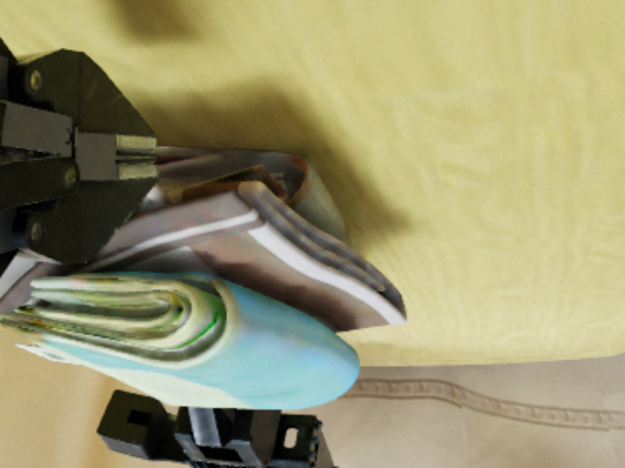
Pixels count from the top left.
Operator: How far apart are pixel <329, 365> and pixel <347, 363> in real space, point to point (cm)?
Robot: 1.7 cm.
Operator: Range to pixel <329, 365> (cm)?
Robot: 25.7 cm.
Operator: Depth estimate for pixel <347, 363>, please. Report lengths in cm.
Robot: 27.2 cm.
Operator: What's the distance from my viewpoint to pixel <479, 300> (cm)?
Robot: 39.9 cm.
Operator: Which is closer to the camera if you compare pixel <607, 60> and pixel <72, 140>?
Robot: Pixel <72, 140>.
